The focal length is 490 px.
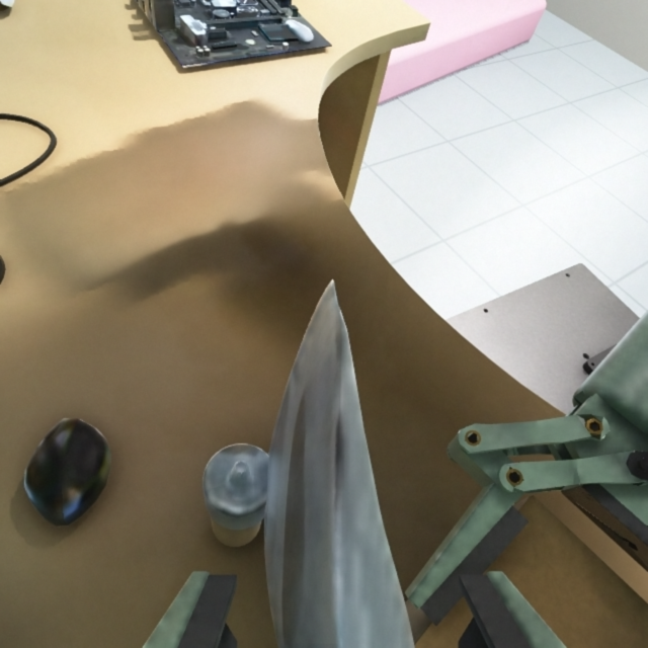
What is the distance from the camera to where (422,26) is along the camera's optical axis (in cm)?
66.3

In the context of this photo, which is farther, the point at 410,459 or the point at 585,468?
the point at 410,459

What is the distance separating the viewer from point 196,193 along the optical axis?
0.40 metres

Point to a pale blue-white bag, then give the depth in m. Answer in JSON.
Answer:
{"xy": [335, 538], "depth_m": 0.109}

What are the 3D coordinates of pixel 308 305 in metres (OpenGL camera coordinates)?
(-0.011, 0.013, -0.347)

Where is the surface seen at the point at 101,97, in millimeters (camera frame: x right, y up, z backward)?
(-205, 209, -450)

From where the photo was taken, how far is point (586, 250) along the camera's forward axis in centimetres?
163.6

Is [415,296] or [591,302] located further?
[591,302]

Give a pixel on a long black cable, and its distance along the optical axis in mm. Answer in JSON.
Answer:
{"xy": [38, 163], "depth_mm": 381}

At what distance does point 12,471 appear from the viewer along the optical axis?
253mm

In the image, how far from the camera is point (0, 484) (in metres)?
0.25

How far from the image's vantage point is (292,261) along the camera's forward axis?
14.54 inches

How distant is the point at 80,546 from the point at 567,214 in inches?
73.32

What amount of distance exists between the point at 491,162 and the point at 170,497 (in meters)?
1.88

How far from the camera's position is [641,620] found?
0.18 m

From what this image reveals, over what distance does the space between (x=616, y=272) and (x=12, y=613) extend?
178.0 cm

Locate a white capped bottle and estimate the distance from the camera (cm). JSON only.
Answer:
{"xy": [241, 480], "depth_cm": 19.1}

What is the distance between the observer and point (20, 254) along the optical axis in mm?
333

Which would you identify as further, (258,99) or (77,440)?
(258,99)
